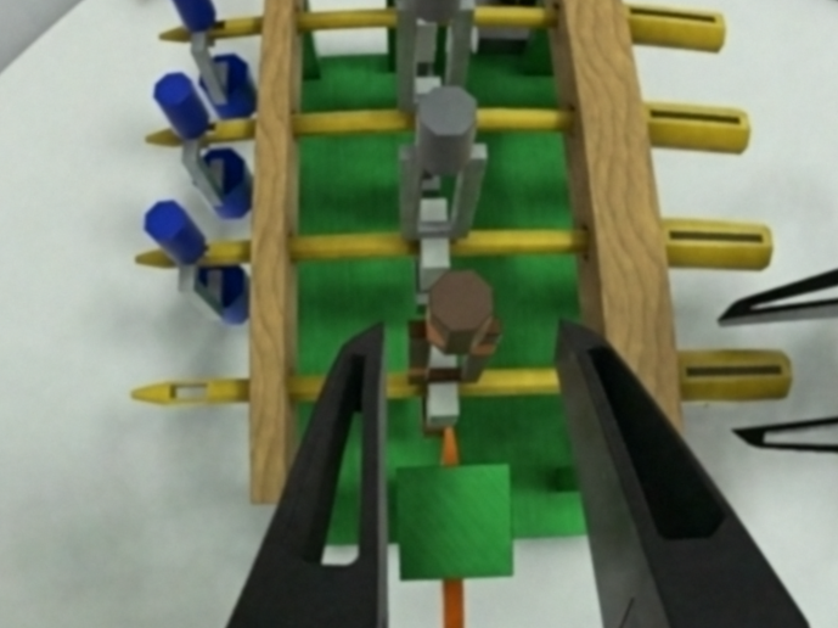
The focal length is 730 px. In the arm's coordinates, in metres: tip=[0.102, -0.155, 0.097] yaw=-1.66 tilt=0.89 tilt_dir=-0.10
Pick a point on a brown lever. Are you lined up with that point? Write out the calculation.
Brown lever: at (466, 320)
Spot straight below the gripper: (448, 396)
Offset right in the image ~ -0.001 m
Offset up in the image ~ 0.004 m
Image right, in the arm's axes = (cos(yaw), sin(yaw)) = (cos(-1.66), sin(-1.66)) = (-0.089, -0.996)
Image up, in the arm's axes = (-sin(yaw), cos(yaw)) = (0.996, -0.089)
Move = offset right * image right + offset up * image up = -0.001 * (-0.089, -0.996) + 0.004 * (0.996, -0.089) = (0.004, 0.001) m
Target = tip + move = (0.102, -0.155) + (0.004, 0.001) = (0.106, -0.154) m
Distance to move = sqrt(0.004**2 + 0.001**2) = 0.004 m
Lined up (within 0.02 m)? 0.004 < 0.02, so yes
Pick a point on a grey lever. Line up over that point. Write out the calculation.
Grey lever: at (437, 133)
Spot straight below the gripper: (448, 396)
Offset right in the image ~ -0.006 m
Offset up in the image ~ 0.044 m
Image right, in the arm's axes = (cos(yaw), sin(yaw)) = (cos(-1.66), sin(-1.66)) = (-0.089, -0.996)
Image up, in the arm's axes = (-sin(yaw), cos(yaw)) = (0.996, -0.089)
Move = offset right * image right + offset up * image up = -0.006 * (-0.089, -0.996) + 0.044 * (0.996, -0.089) = (0.044, 0.002) m
Target = tip + move = (0.102, -0.155) + (0.044, 0.002) = (0.146, -0.153) m
Distance to move = sqrt(0.044**2 + 0.002**2) = 0.044 m
Lined up before the move (within 0.02 m)? 0.044 >= 0.02, so no
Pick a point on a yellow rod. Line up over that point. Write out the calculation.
Yellow rod: at (684, 236)
Spot straight below the gripper: (448, 396)
Offset right in the image ~ 0.076 m
Offset up in the image ~ 0.050 m
Image right, in the arm's axes = (cos(yaw), sin(yaw)) = (cos(-1.66), sin(-1.66)) = (-0.089, -0.996)
Image up, in the arm's axes = (-sin(yaw), cos(yaw)) = (0.996, -0.089)
Move = offset right * image right + offset up * image up = 0.076 * (-0.089, -0.996) + 0.050 * (0.996, -0.089) = (0.043, -0.080) m
Target = tip + move = (0.102, -0.155) + (0.043, -0.080) = (0.145, -0.235) m
Distance to move = sqrt(0.043**2 + (-0.080)**2) = 0.091 m
Lined up before the move (within 0.02 m)? 0.091 >= 0.02, so no
